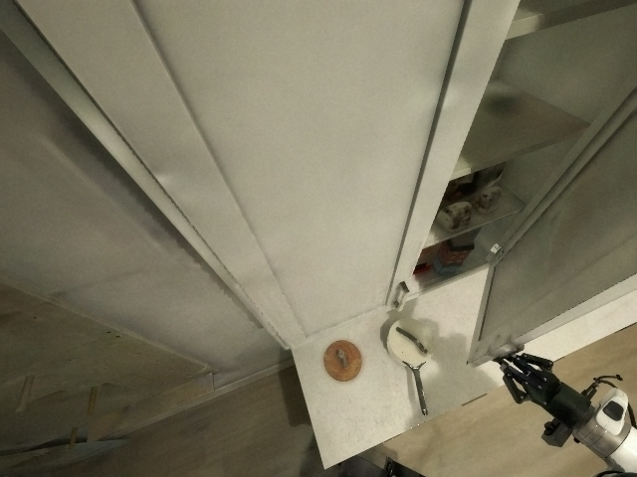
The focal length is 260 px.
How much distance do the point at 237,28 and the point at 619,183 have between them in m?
0.567

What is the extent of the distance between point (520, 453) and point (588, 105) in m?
2.190

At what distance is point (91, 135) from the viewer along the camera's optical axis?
0.475m

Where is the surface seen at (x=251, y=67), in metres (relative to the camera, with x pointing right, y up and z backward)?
(-0.056, 0.144, -0.215)

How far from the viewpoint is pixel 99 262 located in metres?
0.696

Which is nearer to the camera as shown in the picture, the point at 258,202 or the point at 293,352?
the point at 258,202

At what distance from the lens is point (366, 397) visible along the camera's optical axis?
115.6 cm

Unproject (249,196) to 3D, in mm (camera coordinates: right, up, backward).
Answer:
(-85, 52, -314)

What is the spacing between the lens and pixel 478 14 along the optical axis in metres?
0.237

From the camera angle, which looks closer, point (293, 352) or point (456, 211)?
point (456, 211)

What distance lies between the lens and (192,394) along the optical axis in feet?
4.995

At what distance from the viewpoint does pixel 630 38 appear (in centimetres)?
43.6

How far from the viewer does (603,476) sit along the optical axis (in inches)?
18.14

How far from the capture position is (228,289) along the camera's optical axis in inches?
39.58

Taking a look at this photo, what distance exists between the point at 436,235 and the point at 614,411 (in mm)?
465

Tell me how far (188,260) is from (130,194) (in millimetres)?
284

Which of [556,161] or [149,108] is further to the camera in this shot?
[556,161]
